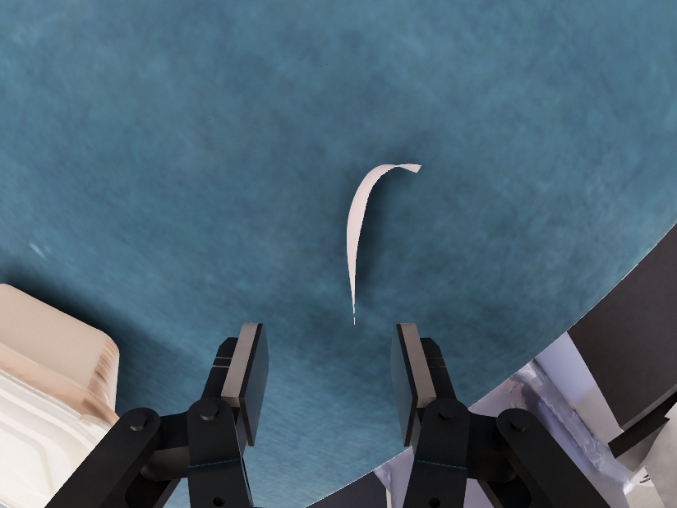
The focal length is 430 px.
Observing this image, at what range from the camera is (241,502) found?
0.075 m

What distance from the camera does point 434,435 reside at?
0.097 m

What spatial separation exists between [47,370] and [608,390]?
348 millimetres

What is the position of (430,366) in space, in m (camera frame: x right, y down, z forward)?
(0.028, 0.034, 0.127)

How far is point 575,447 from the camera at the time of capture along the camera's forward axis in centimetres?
35.8

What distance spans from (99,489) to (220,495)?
0.100 feet

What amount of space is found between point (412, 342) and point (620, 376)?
0.242m

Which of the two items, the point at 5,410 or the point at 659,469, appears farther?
the point at 659,469

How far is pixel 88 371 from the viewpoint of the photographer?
16.5 centimetres

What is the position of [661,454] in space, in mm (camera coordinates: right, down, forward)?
(231, 148, 224)

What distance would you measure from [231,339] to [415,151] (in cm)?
9.3

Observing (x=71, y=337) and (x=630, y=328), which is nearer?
(x=71, y=337)

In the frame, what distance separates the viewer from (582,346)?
1.032 ft

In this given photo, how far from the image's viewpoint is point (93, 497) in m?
0.074

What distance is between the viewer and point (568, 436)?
1.197 ft

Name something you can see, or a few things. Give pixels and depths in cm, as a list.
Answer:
- pink paper strip [373,174]: 14.5 cm
- cream container [28,353]: 15.2 cm

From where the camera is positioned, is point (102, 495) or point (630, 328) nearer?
point (102, 495)

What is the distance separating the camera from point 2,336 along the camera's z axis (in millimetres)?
149
